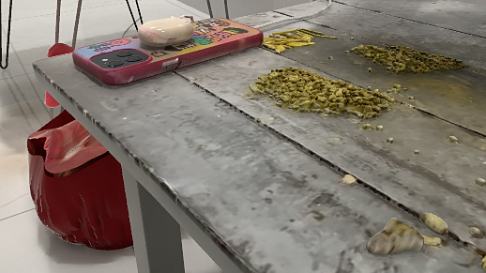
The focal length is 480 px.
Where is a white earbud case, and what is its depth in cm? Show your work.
Location: (148, 33)
Edges: (137, 37), (193, 26)
Size in pixels = √((193 − 137)² + (37 − 26)²) = 57 px
Actual size ≈ 4.7 cm
Distance from the camera = focal length × actual size ÷ size in pixels = 480 × 4.7 ÷ 57 = 39.6 cm
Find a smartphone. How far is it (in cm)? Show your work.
Location: (113, 54)
Edges: (83, 70), (260, 30)
Size in pixels = √((260 − 83)² + (70 − 30)²) = 181 px
Actual size ≈ 16.0 cm
Distance from the camera = focal length × actual size ÷ size in pixels = 480 × 16.0 ÷ 181 = 42.4 cm
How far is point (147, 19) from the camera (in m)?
1.690
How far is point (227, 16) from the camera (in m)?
0.986
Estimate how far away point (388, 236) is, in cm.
20.2
